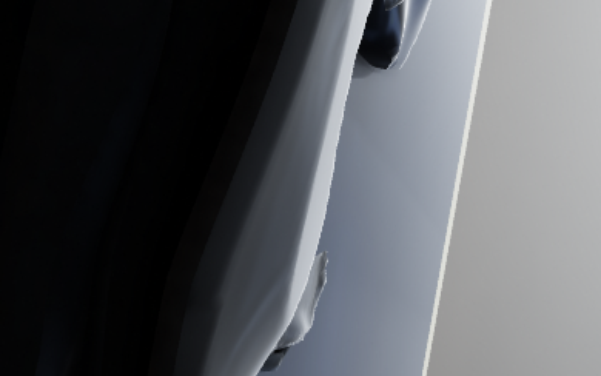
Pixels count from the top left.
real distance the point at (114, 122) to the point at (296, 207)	57 millimetres
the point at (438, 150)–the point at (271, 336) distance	705 millimetres
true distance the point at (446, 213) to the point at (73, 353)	880 millimetres
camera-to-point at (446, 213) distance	1020 millimetres
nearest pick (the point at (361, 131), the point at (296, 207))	the point at (296, 207)
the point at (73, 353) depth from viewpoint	176 millimetres
